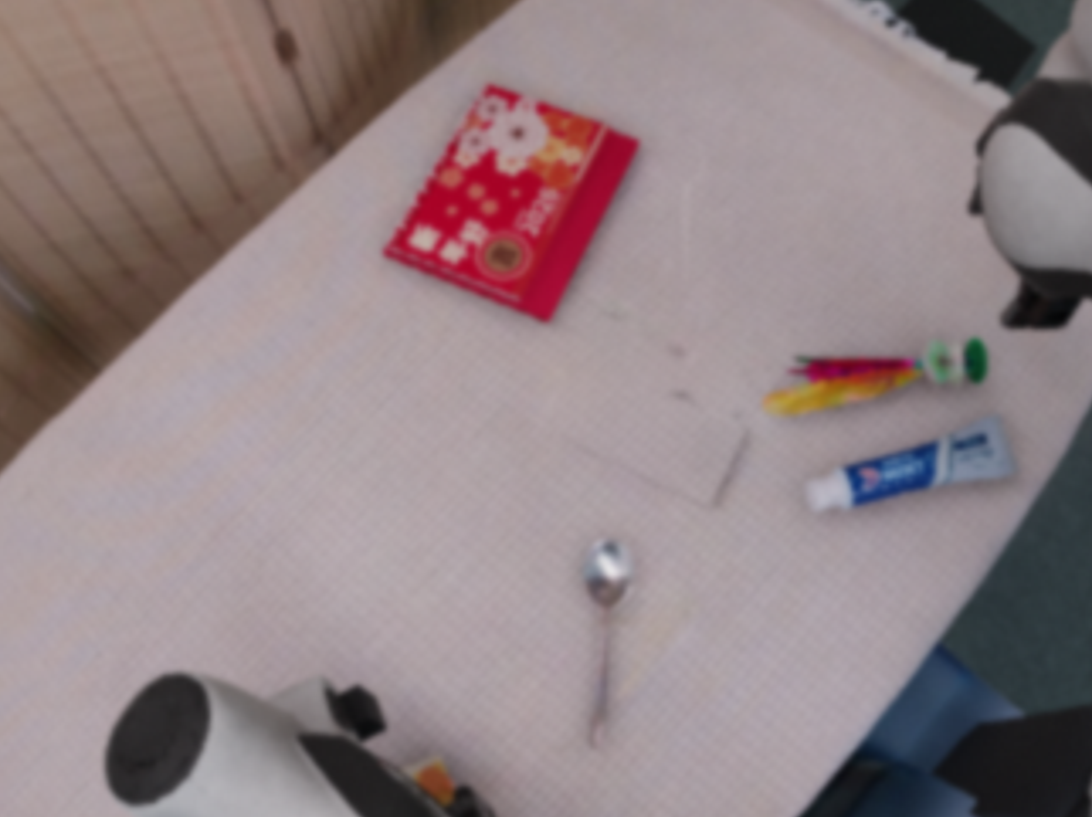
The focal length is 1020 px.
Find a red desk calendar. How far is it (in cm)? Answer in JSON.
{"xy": [534, 232], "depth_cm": 92.4}
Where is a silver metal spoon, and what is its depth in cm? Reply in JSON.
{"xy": [612, 564], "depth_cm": 80.8}
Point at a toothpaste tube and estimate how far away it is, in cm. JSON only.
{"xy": [978, 439], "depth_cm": 81.1}
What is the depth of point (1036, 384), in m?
0.850
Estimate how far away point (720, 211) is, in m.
0.940
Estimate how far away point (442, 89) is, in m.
1.017
